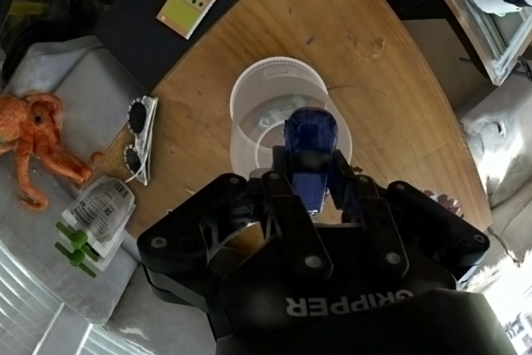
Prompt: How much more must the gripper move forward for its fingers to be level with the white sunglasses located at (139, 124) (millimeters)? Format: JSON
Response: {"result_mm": 131}

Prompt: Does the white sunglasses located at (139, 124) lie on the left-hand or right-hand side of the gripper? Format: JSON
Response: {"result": "left"}

